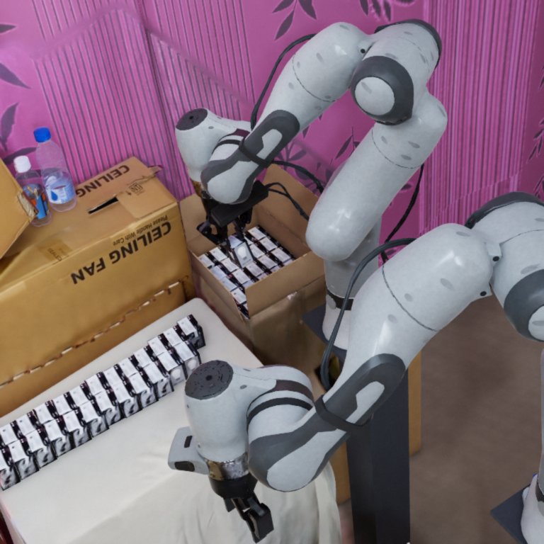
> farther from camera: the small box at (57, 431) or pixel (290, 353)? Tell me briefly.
Pixel (290, 353), I'd say.
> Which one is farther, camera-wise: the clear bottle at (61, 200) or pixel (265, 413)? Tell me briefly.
The clear bottle at (61, 200) is the farther one.
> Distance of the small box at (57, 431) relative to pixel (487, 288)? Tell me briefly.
Somewhere around 99 cm.
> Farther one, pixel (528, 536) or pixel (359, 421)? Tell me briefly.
Pixel (528, 536) is deeper.
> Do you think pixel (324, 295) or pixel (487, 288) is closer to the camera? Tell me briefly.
That would be pixel (487, 288).
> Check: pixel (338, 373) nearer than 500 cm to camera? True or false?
True
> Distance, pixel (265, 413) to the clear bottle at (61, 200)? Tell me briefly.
Just about 87 cm.
